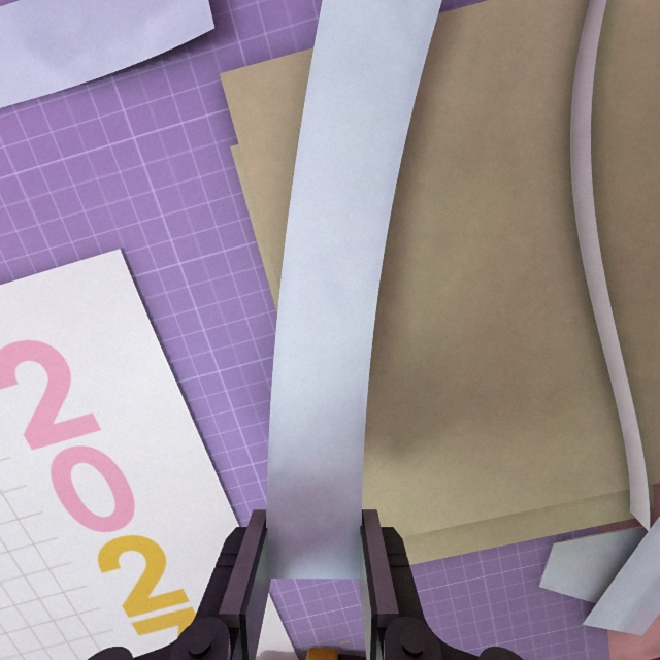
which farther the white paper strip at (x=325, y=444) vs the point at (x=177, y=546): the point at (x=177, y=546)
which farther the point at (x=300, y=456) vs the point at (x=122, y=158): the point at (x=122, y=158)
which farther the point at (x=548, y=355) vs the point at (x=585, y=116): the point at (x=548, y=355)
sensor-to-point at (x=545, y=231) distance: 5 inches
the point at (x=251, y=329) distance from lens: 6 inches
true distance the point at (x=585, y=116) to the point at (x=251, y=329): 6 inches
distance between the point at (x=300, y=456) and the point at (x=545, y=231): 5 inches
